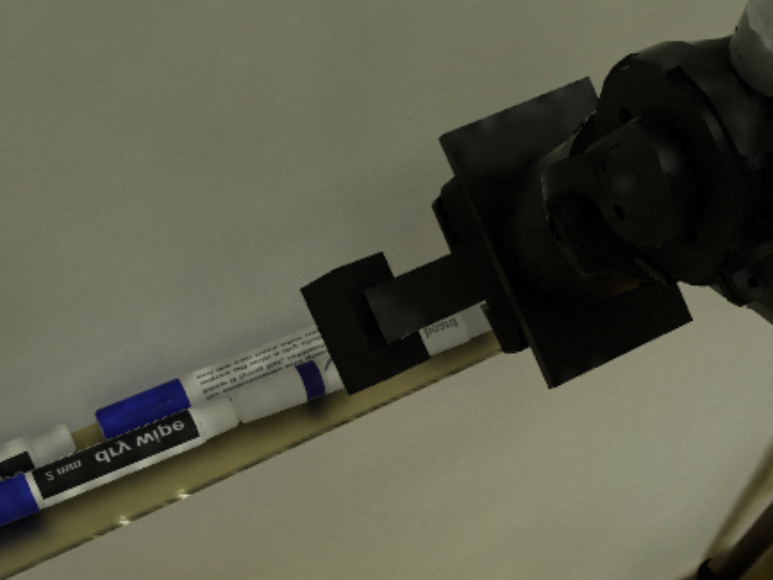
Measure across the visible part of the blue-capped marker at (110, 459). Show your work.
Actual span: about 9.6 cm
Endpoints: (32, 491), (235, 409)
Span in pixels = sqrt((235 - 32)^2 + (491 - 409)^2) = 219 px
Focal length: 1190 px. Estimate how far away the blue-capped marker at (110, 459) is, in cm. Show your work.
Depth = focal length * actual span / span in pixels = 1190 * 9.6 / 219 = 52.2 cm
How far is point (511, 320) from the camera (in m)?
0.462
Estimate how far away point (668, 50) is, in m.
0.311
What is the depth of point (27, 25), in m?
0.385
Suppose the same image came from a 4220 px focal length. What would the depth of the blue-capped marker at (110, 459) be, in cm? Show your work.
Depth = focal length * actual span / span in pixels = 4220 * 9.6 / 219 = 185.0 cm
